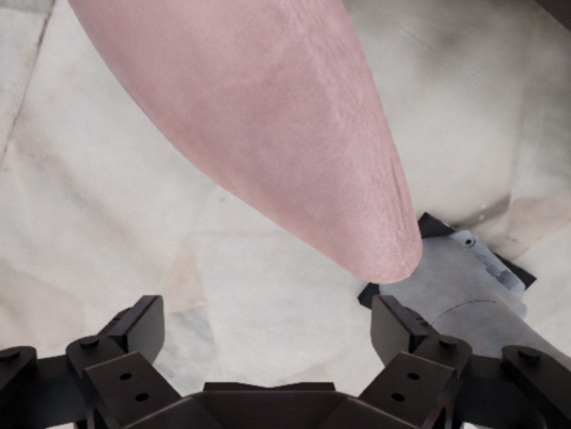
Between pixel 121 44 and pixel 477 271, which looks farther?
pixel 477 271

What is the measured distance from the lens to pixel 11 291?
0.55 m

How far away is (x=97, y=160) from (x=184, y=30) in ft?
1.21

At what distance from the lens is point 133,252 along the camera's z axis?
1.745 ft

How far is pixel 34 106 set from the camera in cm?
45.2

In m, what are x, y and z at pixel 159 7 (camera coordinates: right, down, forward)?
(-0.064, -0.104, 0.178)

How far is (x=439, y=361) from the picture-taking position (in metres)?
0.09

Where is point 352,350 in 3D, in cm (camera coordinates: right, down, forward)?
(11.7, 24.0, 61.3)

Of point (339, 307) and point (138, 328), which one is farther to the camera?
point (339, 307)

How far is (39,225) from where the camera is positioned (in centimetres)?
51.1

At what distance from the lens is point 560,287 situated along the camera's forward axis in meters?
0.58

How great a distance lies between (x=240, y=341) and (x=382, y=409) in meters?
0.57

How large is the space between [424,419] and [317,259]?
0.49 meters

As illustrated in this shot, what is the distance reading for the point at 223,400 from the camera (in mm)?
74

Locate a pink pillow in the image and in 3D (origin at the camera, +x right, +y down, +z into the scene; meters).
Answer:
[298, 55], at (0.006, -0.075, 0.171)

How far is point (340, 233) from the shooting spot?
186mm

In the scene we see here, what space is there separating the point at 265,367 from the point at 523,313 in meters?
0.41

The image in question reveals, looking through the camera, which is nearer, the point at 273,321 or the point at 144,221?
the point at 144,221
